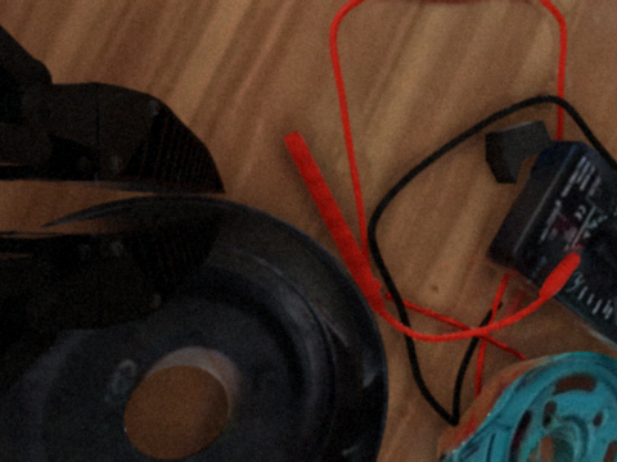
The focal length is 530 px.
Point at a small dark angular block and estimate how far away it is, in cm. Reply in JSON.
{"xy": [513, 152], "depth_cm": 25.8}
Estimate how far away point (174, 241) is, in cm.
15.0
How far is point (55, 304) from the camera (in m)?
0.108
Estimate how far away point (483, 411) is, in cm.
25.4
